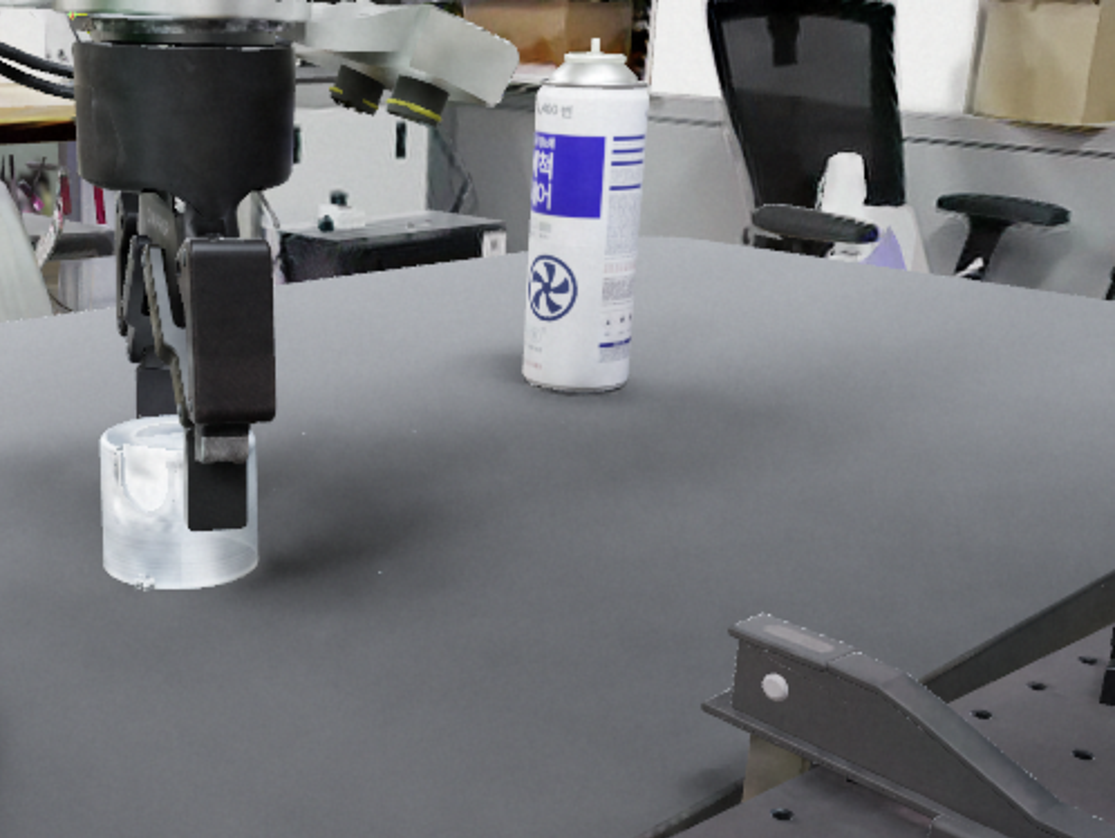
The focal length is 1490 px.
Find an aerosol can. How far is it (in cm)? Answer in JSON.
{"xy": [592, 290], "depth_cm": 81.2}
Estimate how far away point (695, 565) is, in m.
0.583
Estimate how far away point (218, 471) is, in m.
0.514
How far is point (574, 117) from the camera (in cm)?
78.4
